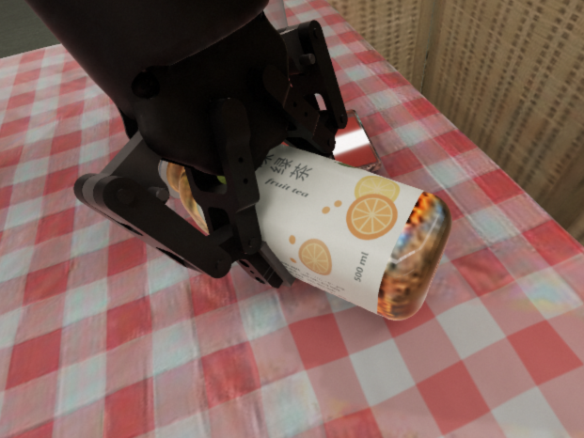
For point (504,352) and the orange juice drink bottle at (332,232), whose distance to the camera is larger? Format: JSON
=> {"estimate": "point (504,352)"}
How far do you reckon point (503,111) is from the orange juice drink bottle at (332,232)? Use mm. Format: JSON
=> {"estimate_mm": 614}
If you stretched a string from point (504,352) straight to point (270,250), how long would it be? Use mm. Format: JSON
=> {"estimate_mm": 157}
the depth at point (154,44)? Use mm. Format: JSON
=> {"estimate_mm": 105}
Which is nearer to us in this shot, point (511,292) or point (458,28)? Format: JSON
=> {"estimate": "point (511,292)"}
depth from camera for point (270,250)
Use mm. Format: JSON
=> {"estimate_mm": 170}
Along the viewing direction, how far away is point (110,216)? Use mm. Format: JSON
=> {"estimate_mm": 130}
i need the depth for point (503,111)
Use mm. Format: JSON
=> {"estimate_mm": 573}
